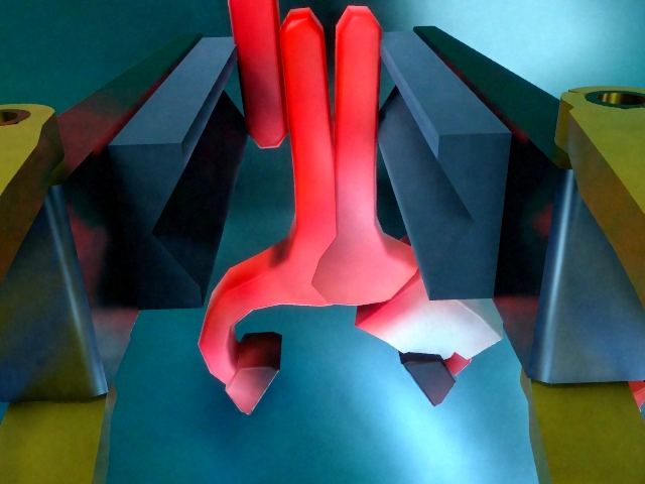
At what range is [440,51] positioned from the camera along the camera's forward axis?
10.1 cm

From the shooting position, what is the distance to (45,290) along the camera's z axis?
5.6 centimetres

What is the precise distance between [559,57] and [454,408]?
4.61 inches

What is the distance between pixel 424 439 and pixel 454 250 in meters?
0.165

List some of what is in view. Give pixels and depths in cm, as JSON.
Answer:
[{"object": "red clamp", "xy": [396, 310], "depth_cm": 14.2}]

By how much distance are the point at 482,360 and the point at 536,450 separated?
15.3 cm

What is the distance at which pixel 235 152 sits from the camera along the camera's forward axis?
11.3 cm

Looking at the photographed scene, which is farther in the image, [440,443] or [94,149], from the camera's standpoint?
[440,443]

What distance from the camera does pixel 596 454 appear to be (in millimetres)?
55

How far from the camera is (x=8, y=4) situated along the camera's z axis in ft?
0.512

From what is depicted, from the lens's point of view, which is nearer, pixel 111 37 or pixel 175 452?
pixel 111 37

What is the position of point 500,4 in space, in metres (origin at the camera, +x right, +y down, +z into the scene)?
(0.044, -0.059, 0.158)

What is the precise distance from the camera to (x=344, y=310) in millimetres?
197

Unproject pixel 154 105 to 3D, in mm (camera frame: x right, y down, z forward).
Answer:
(-21, -17, 79)

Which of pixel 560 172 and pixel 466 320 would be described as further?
pixel 466 320

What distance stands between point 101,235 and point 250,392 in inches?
3.73

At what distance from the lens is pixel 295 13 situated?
0.117m

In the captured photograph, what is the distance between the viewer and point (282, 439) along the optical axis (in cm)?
22.0
